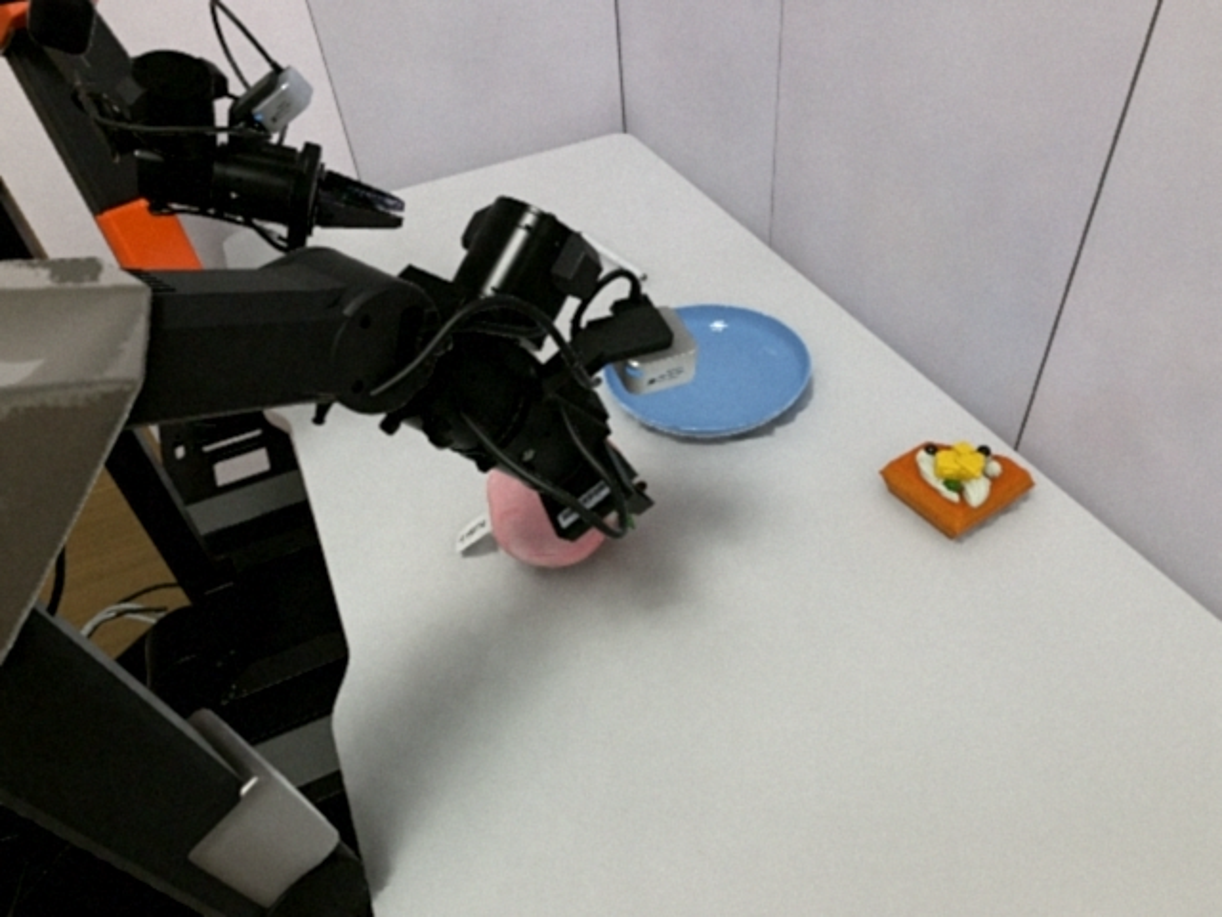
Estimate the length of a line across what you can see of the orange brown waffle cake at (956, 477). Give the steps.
Real span ≈ 7.2 cm
Endpoints: (935, 443), (983, 521)
Span in pixels = √((983 − 935)² + (521 − 443)²) = 92 px
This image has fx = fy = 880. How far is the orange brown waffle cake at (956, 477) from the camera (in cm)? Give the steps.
Distance = focal length × real span ÷ span in pixels = 880 × 7.2 ÷ 92 = 68.9 cm
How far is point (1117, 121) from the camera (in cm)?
57.3
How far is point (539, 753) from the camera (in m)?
0.59
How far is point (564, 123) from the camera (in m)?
1.28
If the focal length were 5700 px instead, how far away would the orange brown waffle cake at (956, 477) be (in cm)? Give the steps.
Distance = focal length × real span ÷ span in pixels = 5700 × 7.2 ÷ 92 = 446.1 cm
